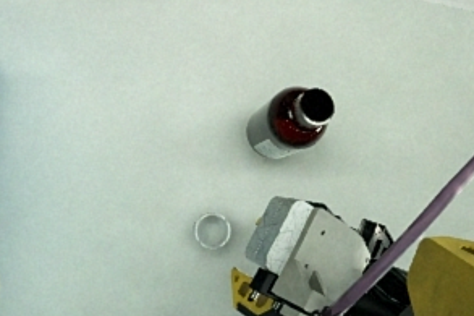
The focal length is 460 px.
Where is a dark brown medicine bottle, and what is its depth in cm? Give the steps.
Pixel: (269, 132)
Edge pixels: (271, 97), (310, 146)
Size in pixels = √((310 − 271)² + (146 − 97)²) = 63 px
Physical size ≈ 4.5 cm
Depth = focal length × physical size / size in pixels = 460 × 4.5 / 63 = 32.9 cm
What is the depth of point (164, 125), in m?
0.403
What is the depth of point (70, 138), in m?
0.393
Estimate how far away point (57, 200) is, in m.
0.384
